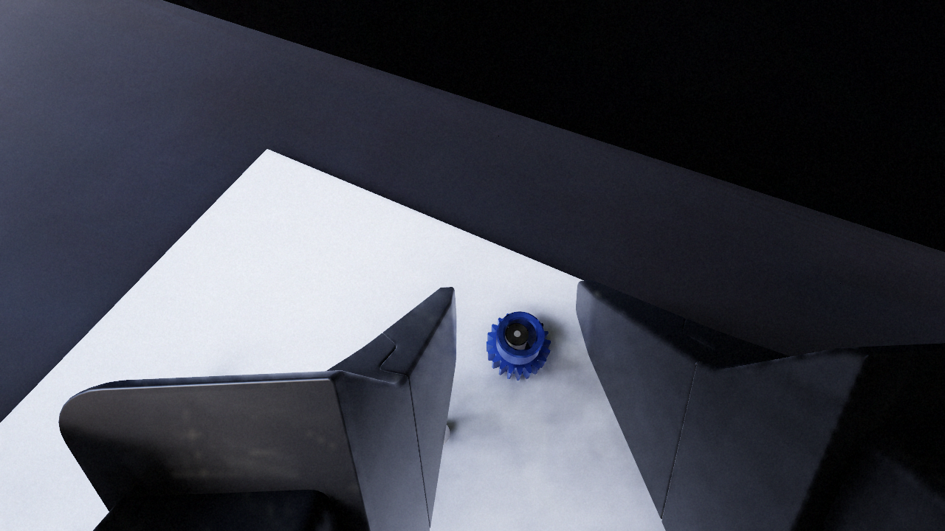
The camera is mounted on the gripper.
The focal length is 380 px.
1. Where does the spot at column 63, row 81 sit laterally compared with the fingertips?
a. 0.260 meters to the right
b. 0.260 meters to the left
b.
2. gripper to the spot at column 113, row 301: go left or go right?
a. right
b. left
b.
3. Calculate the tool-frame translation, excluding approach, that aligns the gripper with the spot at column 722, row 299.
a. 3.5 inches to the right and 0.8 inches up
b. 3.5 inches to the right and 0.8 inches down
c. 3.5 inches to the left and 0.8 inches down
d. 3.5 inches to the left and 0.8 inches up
b.
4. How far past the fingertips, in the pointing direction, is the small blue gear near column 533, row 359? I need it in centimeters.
0.8 centimeters.
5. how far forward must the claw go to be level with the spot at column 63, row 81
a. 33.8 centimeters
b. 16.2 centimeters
b.
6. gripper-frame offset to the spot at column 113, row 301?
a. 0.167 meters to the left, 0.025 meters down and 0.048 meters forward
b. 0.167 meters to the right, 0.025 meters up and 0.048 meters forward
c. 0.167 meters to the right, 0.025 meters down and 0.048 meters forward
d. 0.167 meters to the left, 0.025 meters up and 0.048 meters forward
a.
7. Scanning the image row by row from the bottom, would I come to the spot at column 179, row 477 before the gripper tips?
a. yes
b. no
a.
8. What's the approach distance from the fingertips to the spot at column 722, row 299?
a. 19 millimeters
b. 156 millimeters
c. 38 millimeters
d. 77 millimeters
c.
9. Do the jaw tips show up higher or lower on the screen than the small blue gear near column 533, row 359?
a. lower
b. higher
b.
